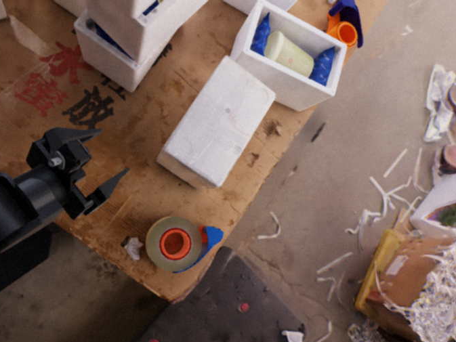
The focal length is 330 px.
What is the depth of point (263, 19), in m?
0.81
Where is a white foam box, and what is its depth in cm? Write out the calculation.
Position in the image: (199, 147)
Endpoints: (183, 180), (253, 75)
Size in the image = sqrt((253 - 183)**2 + (180 - 75)**2) = 126 px
Actual size ~ 28.7 cm
Depth = focal length * actual size / size in the image = 330 * 28.7 / 126 = 75.2 cm
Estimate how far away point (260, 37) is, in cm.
80.8
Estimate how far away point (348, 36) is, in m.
1.00
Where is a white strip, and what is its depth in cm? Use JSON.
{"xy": [294, 341], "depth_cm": 149.3}
